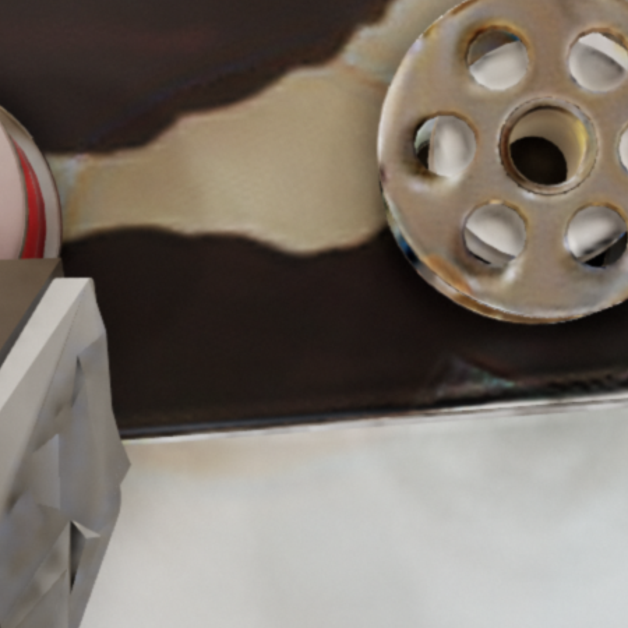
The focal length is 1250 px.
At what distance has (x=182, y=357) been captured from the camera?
10.7cm

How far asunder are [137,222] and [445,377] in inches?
1.16

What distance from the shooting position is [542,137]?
0.106 m

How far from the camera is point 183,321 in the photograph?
107mm

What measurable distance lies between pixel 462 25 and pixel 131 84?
30 mm

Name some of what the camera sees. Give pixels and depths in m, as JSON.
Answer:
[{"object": "metal bobbin", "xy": [604, 131], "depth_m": 0.094}]

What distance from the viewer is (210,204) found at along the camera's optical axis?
0.108m

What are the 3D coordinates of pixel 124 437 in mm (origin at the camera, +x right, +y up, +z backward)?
(-16, -10, -108)

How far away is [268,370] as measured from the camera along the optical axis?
4.19 inches

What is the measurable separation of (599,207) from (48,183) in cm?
4.6

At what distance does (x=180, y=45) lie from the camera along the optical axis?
4.27 inches

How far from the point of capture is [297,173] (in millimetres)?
107

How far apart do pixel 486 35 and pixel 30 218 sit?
0.041m

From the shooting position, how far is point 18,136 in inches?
4.21

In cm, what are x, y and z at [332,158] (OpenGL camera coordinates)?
(0.2, 1.3, -10.7)
